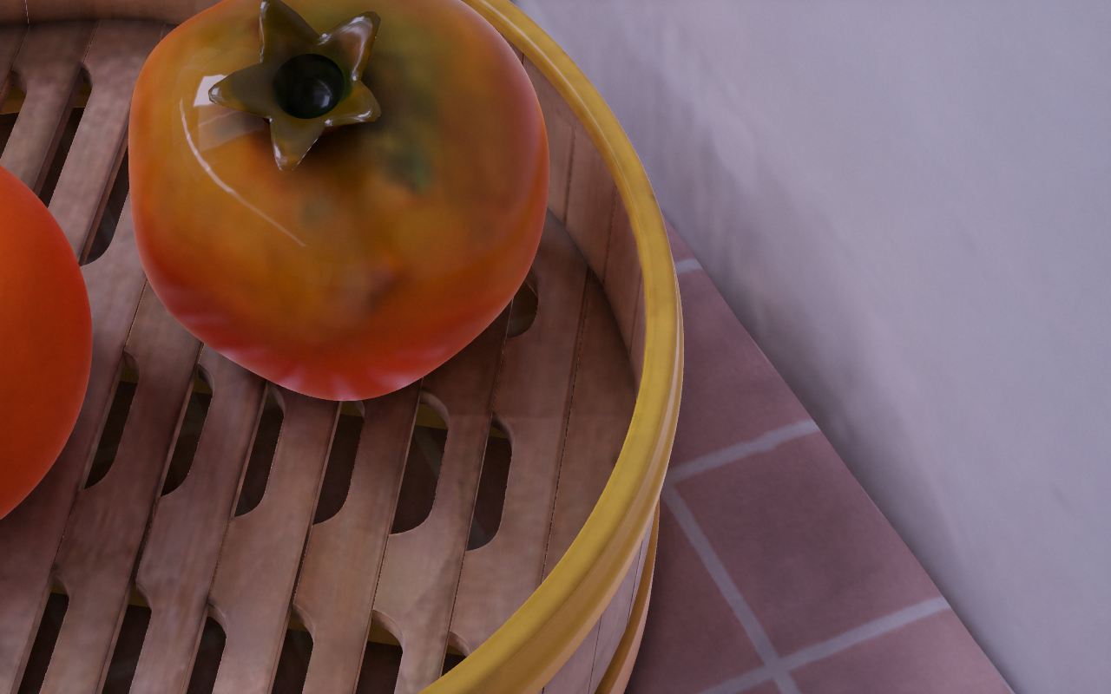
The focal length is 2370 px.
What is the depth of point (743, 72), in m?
0.466
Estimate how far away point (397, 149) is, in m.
0.393
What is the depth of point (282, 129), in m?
0.384
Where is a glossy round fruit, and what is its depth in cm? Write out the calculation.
Position in the image: (412, 180)
Opposite edges: (130, 200), (547, 200)
Size in pixels = 547 - 130 = 417 px
True size ≈ 7.1 cm
Depth = focal length · true size / size in pixels = 2370 · 7.1 / 417 = 40.4 cm
